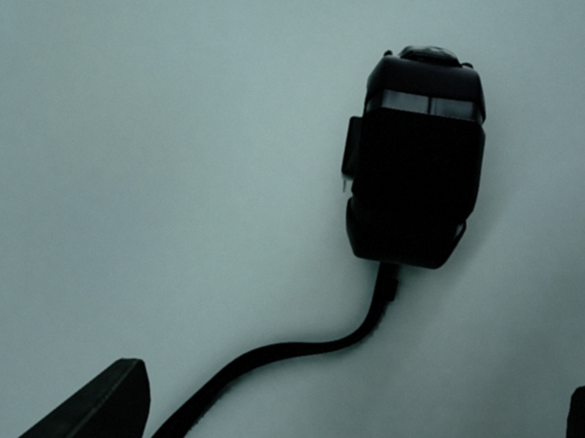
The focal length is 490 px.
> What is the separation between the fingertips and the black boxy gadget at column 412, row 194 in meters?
I'd put it at 0.075 m.
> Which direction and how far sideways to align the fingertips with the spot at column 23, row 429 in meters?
Estimate: 0.143 m to the left.
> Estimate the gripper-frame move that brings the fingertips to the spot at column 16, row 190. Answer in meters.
Move 0.169 m to the left, 0.039 m down and 0.131 m forward.
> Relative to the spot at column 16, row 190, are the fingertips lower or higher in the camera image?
The fingertips are lower in the camera image.
